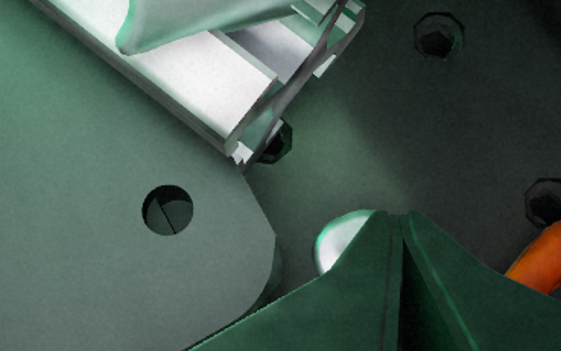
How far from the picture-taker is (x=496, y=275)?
0.385 ft

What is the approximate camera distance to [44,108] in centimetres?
15.8

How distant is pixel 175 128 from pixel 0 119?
0.021m

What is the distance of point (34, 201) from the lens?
15.6cm

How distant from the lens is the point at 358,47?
6.59 inches

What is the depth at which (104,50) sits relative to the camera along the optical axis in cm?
14.4

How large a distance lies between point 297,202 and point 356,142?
0.035 ft

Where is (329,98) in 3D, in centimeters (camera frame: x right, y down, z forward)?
(0.6, -1.0, 16.6)

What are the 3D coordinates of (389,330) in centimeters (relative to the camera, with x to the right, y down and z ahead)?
(0.8, 1.2, 10.3)

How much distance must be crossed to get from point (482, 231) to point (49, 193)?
52mm

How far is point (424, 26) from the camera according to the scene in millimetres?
169

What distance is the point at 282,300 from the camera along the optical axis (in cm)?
11.0

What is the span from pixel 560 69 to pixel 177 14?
5.5 centimetres

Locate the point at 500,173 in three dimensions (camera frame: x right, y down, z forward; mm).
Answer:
(27, 0, 163)

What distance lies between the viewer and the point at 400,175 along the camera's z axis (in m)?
0.164

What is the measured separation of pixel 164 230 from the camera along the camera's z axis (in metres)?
0.158
